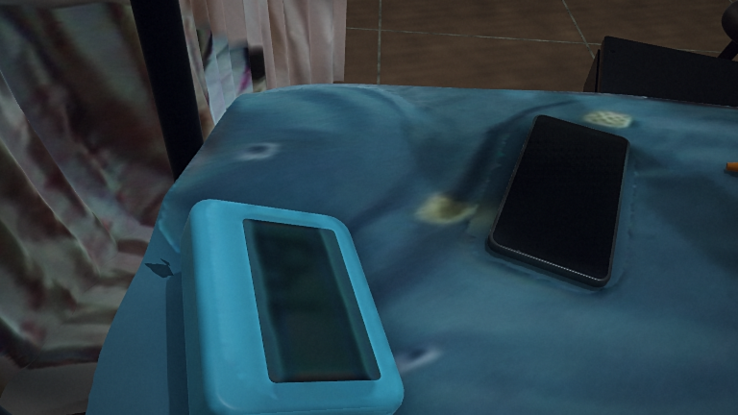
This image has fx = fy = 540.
line length the black smartphone at (567, 170) to pixel (264, 254) (cm): 24.4
foreground pick, pixel (403, 36) vs the black smartphone at (567, 170): black smartphone at (567, 170)
pixel (370, 377) camera range (cm): 25.4
pixel (170, 93) z-depth (cm): 42.2
which nearer pixel (710, 10) vs pixel (578, 65): pixel (578, 65)
pixel (138, 26) depth from viewpoint (cm): 38.6
pixel (264, 254) distance to camera (cm): 28.2
